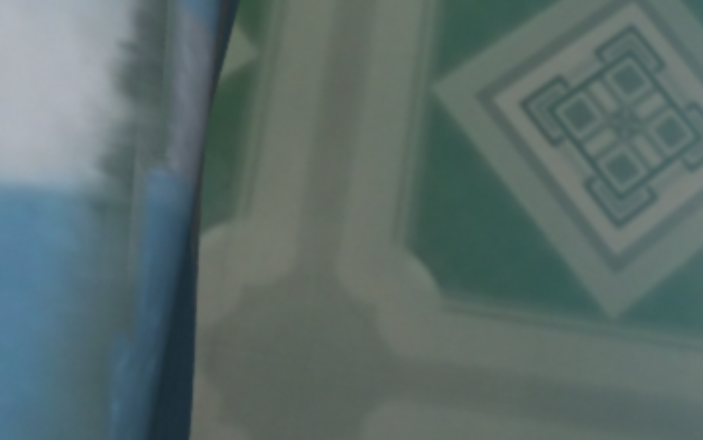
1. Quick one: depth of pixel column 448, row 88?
32.6 inches.
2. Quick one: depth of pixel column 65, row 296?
7.6 inches.
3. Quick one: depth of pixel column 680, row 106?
33.5 inches.
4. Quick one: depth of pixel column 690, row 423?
30.8 inches.
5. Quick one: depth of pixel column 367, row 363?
30.1 inches.
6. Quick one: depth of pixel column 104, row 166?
7.9 inches.
